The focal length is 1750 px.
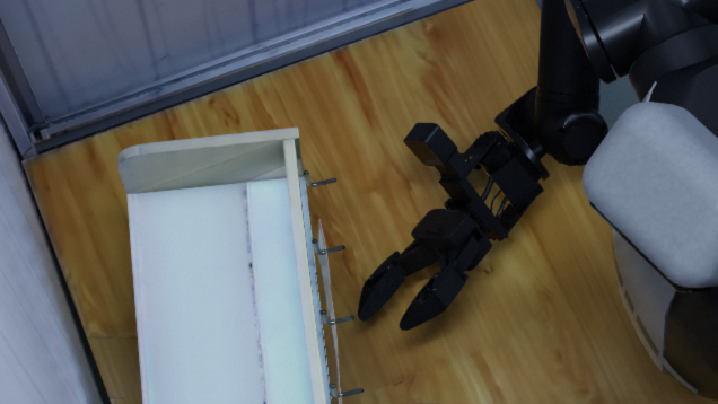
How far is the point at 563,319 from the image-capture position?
7.122ft

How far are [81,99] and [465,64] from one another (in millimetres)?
509

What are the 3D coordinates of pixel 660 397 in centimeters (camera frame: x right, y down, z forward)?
(36.8, 23.9, 213.4)

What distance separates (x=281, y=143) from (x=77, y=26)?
1.399ft

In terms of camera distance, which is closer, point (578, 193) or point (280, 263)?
point (280, 263)

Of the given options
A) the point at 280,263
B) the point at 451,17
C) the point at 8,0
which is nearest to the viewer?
the point at 280,263

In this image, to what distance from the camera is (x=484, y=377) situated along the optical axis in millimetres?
2143

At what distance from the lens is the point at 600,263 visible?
7.211 feet

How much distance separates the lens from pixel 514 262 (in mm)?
2198

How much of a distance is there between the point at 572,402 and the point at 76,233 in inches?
25.82

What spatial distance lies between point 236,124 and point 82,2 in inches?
11.05

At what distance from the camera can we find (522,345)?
2158mm

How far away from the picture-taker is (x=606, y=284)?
2.187m

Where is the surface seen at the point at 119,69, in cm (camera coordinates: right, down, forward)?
(-31.2, -17.3, 227.9)

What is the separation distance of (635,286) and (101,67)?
82.8 cm

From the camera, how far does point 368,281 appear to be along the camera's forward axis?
2101 millimetres

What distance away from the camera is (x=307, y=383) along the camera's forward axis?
184.2 centimetres

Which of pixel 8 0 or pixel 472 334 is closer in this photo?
pixel 8 0

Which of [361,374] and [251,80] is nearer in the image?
[361,374]

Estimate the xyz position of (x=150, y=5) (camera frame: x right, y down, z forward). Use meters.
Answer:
(-0.257, -0.243, 2.161)

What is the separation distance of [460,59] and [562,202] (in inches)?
9.40

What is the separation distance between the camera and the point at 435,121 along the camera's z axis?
2269 mm

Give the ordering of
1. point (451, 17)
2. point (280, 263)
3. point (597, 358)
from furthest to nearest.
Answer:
point (451, 17), point (597, 358), point (280, 263)
